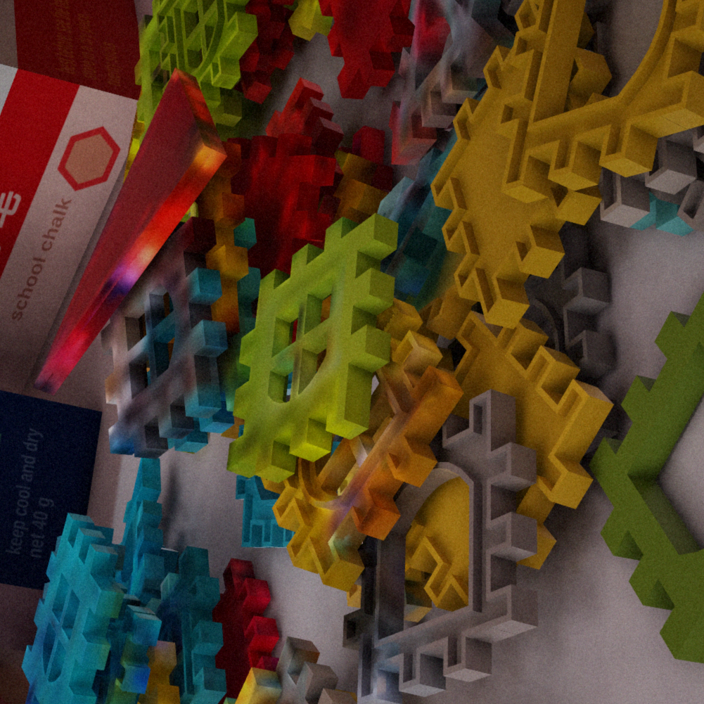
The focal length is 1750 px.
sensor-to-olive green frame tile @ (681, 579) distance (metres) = 0.28
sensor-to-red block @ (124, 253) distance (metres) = 0.42
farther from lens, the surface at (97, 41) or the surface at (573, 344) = surface at (97, 41)
